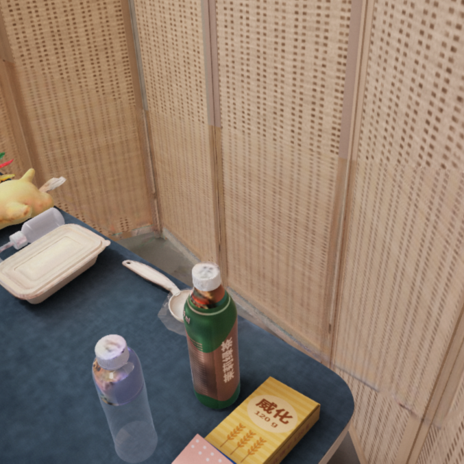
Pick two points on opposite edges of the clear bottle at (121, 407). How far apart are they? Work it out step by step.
Physical size ≈ 5.0 cm
Opposite edges: (104, 413), (148, 399)
Size in the image = √((148 − 104)² + (413 − 399)²) = 46 px
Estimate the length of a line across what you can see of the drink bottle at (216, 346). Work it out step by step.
Physical size ≈ 6.1 cm
Opposite edges: (187, 348), (238, 345)
Size in the image = √((238 − 187)² + (348 − 345)²) = 51 px
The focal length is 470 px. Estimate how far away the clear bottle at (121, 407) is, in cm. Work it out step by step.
Distance from the camera = focal length × physical size ÷ size in the image = 470 × 5.0 ÷ 46 = 51.1 cm
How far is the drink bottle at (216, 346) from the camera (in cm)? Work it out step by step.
Distance from the camera = focal length × physical size ÷ size in the image = 470 × 6.1 ÷ 51 = 56.2 cm
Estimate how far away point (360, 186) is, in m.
1.002
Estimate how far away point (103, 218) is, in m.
2.036
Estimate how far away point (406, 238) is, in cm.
81.5
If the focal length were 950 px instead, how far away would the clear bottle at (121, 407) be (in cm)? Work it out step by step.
Distance from the camera = focal length × physical size ÷ size in the image = 950 × 5.0 ÷ 46 = 103.3 cm
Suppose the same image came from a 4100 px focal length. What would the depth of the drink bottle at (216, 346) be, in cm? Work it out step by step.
Distance from the camera = focal length × physical size ÷ size in the image = 4100 × 6.1 ÷ 51 = 490.4 cm
